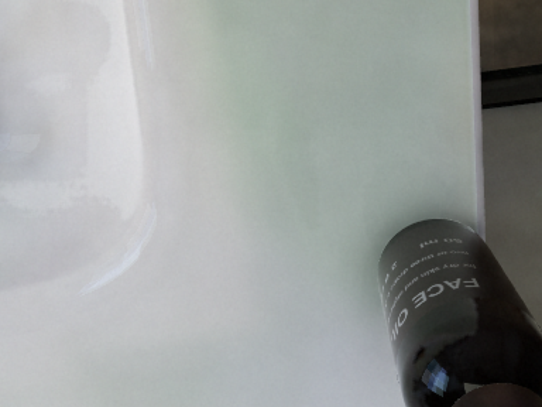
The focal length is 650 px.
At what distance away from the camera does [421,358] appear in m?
0.148

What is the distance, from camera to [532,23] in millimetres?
1017

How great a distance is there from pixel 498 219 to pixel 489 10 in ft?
1.959

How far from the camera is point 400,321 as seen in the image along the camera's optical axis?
0.549 ft

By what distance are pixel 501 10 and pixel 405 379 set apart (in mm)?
985

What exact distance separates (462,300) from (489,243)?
0.357m

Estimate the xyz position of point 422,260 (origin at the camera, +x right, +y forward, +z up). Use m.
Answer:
(0.042, 0.181, -0.016)

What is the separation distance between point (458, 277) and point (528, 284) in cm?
28.7

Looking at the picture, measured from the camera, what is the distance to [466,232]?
197 mm

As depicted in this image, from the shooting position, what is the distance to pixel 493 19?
40.12 inches

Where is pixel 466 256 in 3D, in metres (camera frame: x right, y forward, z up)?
(0.054, 0.178, -0.015)

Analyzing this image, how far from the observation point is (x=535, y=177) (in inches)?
24.14

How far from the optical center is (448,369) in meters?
0.142

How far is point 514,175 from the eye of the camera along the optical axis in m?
0.626

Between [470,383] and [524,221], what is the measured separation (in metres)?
0.415

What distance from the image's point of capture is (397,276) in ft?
0.609

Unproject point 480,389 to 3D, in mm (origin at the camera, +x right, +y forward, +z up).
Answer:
(44, 135, -39)
